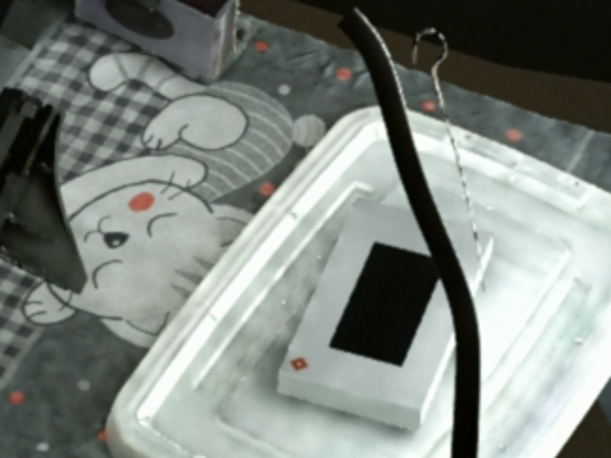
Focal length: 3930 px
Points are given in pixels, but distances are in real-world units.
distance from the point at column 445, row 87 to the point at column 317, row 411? Roughly 0.34 m.
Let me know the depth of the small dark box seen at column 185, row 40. Its depth is about 2.86 m.
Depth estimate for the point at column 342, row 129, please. Roughly 2.83 m from the viewpoint.
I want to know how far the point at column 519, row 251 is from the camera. Maybe 2.76 m.
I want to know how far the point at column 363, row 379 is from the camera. About 2.64 m from the camera.
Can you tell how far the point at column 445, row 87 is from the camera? About 2.89 m from the camera.
